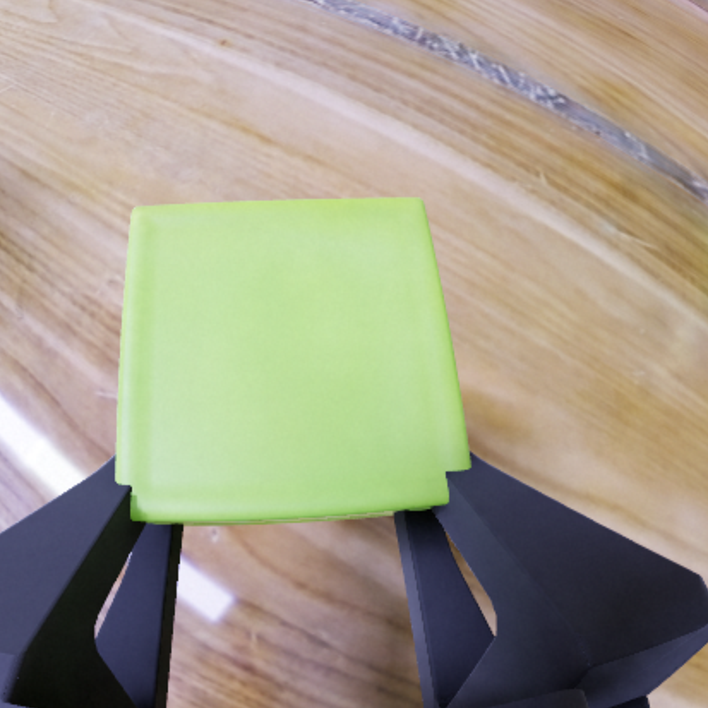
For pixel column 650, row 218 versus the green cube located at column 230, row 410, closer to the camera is the green cube located at column 230, row 410.
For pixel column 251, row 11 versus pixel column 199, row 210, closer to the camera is pixel column 199, row 210.
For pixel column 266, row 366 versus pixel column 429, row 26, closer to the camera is pixel column 266, row 366.
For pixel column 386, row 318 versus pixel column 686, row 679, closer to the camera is pixel column 386, row 318.
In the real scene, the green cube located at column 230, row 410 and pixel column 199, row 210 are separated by 36 millimetres, point to point.
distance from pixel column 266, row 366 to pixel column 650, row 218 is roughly 258 millimetres
